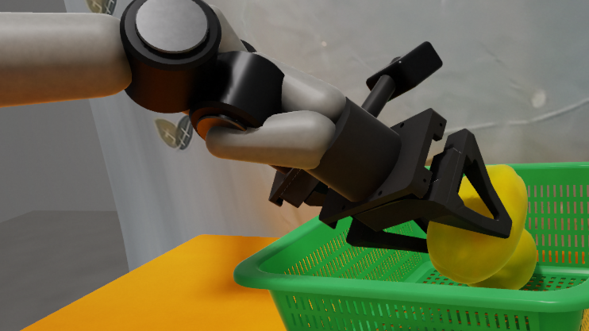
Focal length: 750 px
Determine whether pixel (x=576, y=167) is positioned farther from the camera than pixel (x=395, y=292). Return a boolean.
True
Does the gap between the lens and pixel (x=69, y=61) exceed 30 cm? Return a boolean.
True
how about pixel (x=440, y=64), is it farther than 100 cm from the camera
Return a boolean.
False
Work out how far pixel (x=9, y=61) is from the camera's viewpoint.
About 43.9 cm
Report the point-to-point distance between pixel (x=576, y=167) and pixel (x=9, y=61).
About 52.6 cm
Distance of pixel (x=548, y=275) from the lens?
About 73.7 cm
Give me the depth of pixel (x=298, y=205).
About 73.2 cm
